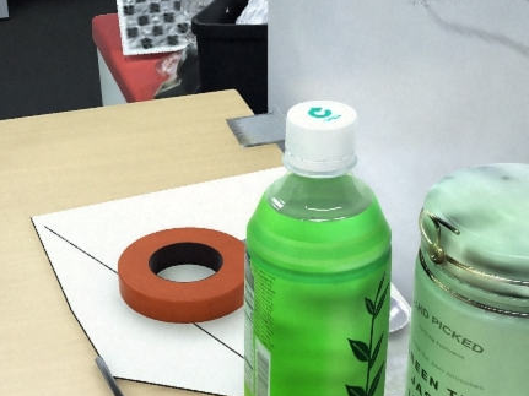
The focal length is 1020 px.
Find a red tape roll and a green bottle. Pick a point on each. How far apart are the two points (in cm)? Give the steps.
Red tape roll: at (135, 289), depth ~ 65.8 cm
Green bottle: at (305, 373), depth ~ 46.3 cm
Difference in the image plane ~ 7.9 cm
Depth difference = 65.8 - 46.3 = 19.5 cm
Distance = sqrt(difference in the image plane**2 + depth difference**2) = sqrt(7.9**2 + 19.5**2) = 21.0 cm
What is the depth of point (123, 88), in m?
1.526
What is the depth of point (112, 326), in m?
0.655
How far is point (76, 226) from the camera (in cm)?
77.0
